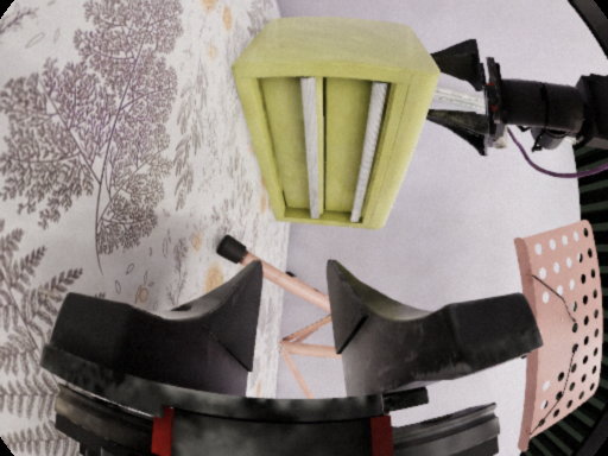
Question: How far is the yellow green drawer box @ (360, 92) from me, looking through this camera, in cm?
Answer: The depth is 21.6 centimetres.

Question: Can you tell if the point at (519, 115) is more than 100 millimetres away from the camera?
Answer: Yes.

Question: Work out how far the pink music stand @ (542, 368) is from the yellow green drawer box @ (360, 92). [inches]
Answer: Looks like 20.6 inches.

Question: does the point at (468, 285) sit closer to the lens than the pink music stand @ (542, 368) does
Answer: No.

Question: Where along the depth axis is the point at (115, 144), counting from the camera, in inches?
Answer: The camera is 3.5 inches from the point at (115, 144).

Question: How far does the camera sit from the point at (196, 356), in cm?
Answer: The point at (196, 356) sits about 5.8 centimetres away.

